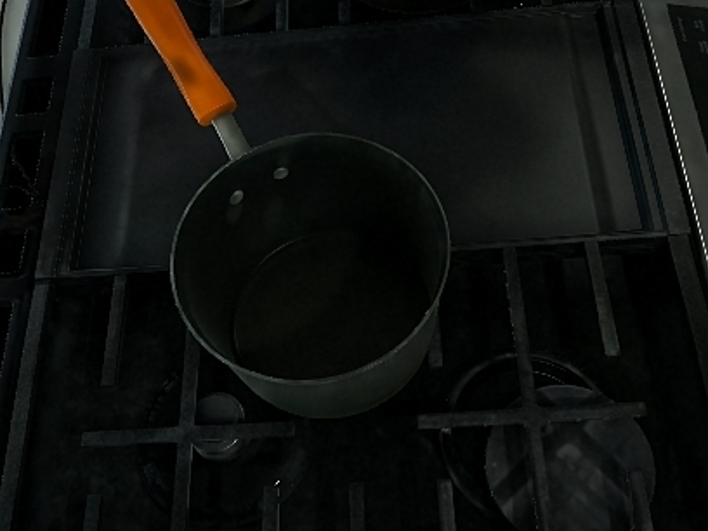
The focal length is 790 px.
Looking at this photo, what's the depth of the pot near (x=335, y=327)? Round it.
56 cm
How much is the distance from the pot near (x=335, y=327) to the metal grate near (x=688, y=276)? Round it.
25 cm
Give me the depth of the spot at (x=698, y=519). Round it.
53 cm
